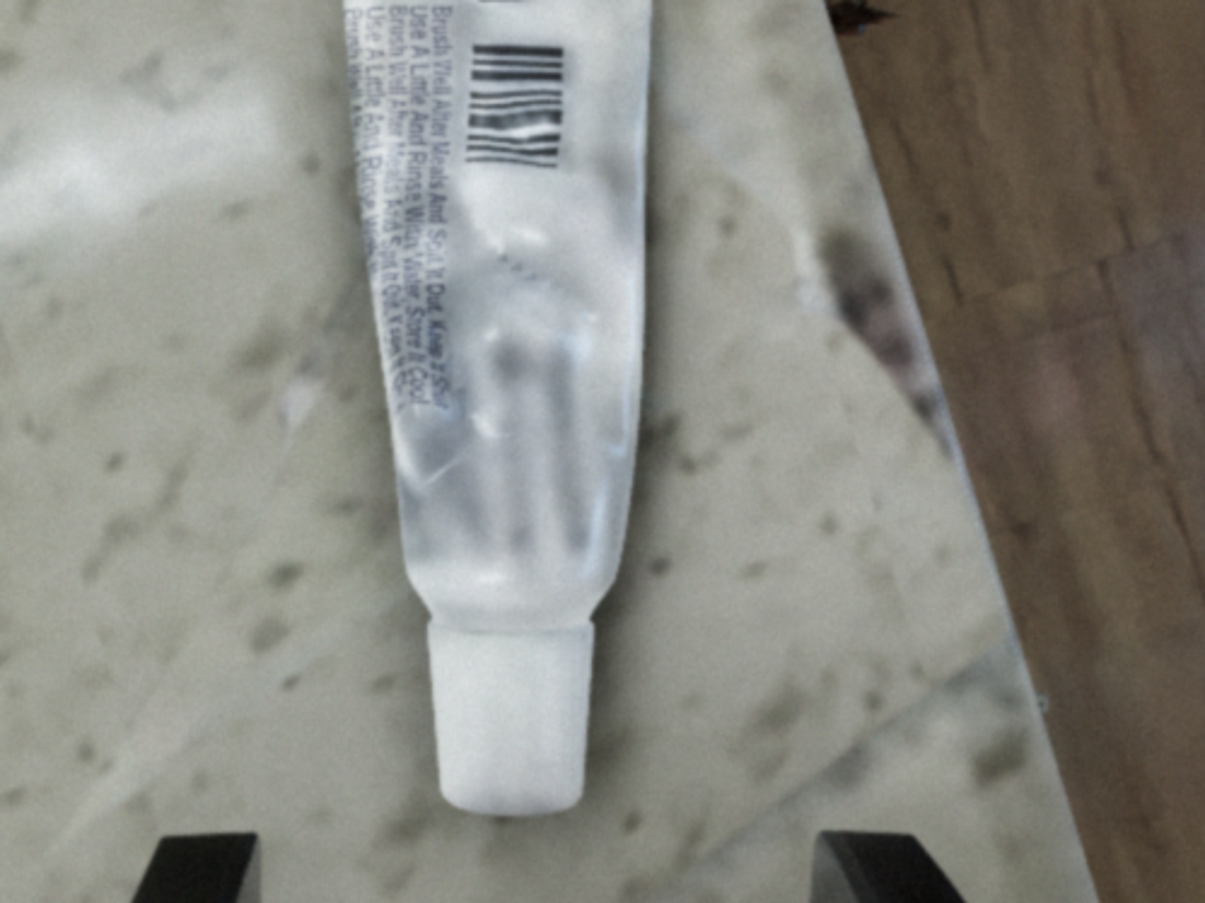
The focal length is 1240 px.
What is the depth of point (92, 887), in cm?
15.1
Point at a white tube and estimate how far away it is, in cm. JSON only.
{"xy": [447, 124], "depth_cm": 14.1}
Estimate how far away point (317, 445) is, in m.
0.150
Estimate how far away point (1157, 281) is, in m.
0.999
